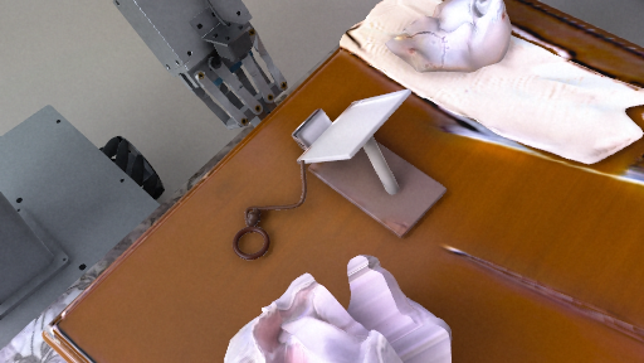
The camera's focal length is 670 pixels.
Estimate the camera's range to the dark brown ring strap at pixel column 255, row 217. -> 20 inches.
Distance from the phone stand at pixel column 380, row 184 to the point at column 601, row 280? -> 7 inches.
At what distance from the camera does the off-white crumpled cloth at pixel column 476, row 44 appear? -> 22 inches.
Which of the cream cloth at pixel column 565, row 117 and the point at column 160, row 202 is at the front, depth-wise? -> The cream cloth at pixel column 565, row 117.
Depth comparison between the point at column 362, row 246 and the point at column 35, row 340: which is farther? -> The point at column 35, row 340.
